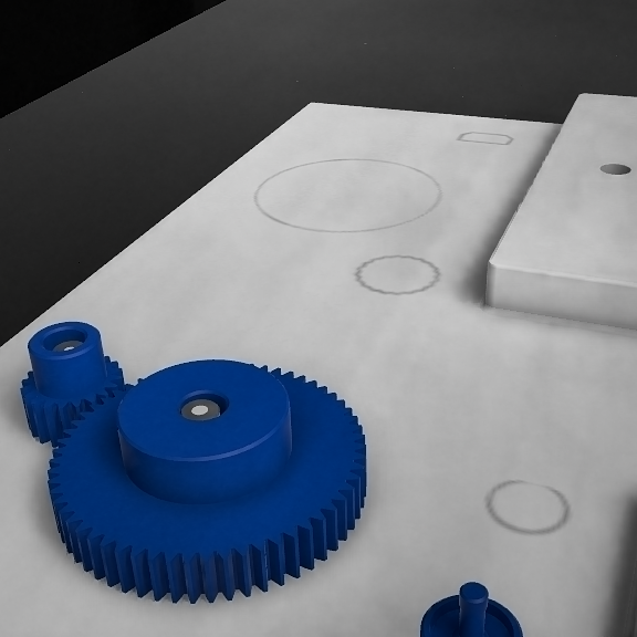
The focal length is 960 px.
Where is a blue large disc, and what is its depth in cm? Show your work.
Pixel: (202, 505)
Opposite edges: (51, 499), (366, 462)
Size in pixels = sqrt((366 - 51)^2 + (499 - 462)^2) = 317 px
Physical size ≈ 6.0 cm
Distance from the camera = focal length * physical size / size in pixels = 960 * 6.0 / 317 = 18.2 cm
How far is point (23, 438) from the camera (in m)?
0.21
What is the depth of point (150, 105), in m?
0.44
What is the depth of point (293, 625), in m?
0.16
